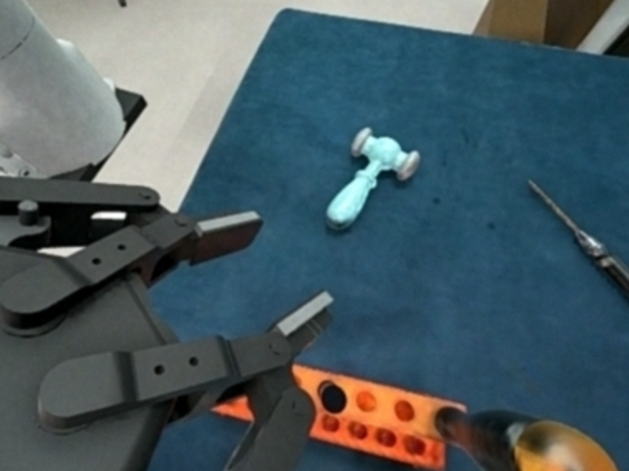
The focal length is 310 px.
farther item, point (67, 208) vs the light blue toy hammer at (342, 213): The light blue toy hammer at (342, 213)
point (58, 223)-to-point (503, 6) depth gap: 1057mm
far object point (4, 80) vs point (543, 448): Point (4, 80)
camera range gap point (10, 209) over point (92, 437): 25mm
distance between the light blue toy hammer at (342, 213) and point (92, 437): 288mm
